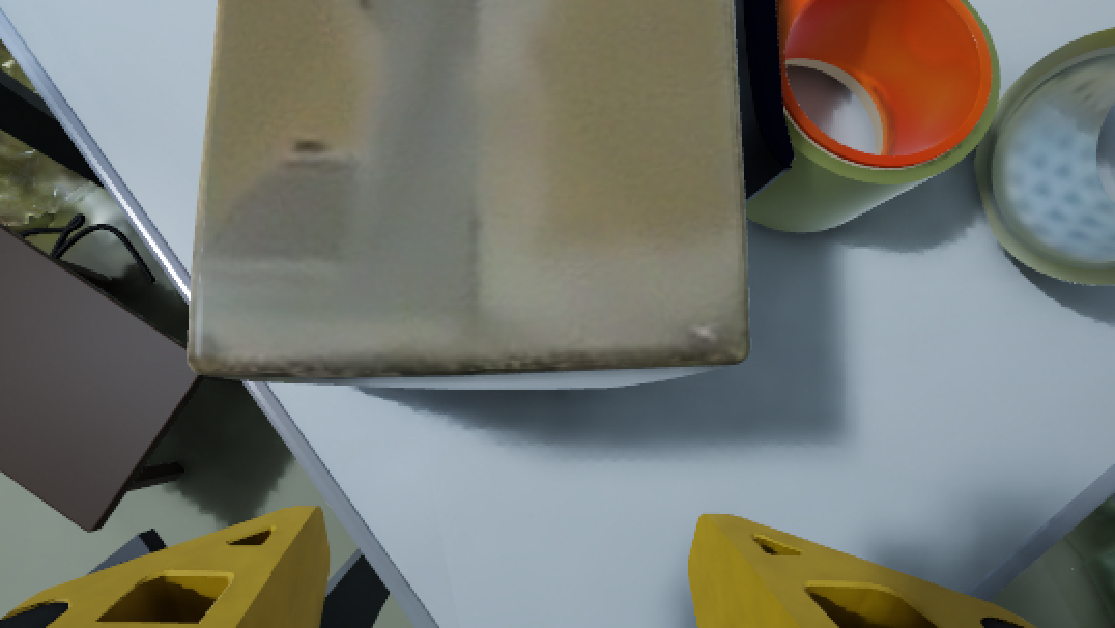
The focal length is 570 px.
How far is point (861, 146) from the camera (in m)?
0.266
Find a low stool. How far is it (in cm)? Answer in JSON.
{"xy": [54, 343], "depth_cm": 75.1}
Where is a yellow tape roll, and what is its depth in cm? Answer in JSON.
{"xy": [1095, 241], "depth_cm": 23.8}
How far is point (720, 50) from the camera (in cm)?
13.6
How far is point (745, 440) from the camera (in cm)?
25.0
